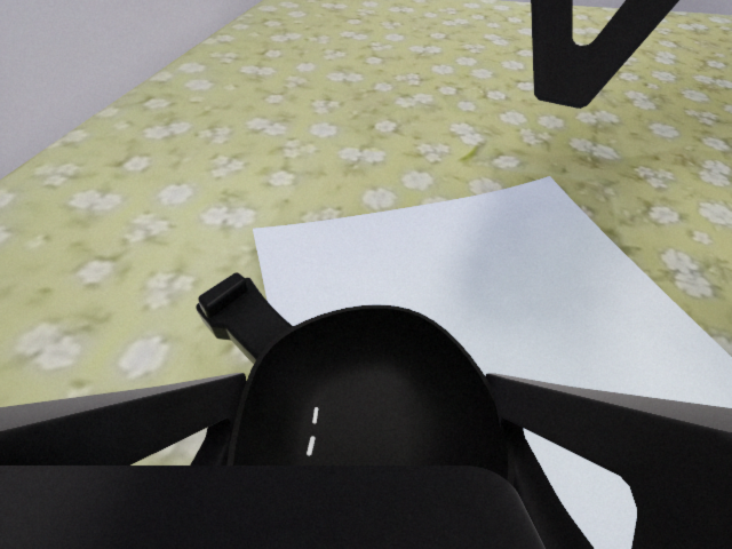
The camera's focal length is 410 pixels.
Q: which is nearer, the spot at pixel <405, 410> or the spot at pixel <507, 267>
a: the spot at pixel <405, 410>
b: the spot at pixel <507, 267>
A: a
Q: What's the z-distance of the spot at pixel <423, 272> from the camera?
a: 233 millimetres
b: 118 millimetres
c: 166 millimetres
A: a
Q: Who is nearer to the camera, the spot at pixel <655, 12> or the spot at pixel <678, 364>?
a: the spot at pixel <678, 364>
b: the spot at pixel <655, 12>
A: b
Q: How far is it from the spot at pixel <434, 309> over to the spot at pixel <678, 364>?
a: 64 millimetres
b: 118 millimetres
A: b
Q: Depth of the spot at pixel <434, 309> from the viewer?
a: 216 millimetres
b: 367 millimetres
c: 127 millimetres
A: a
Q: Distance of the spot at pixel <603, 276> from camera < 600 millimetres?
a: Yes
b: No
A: a
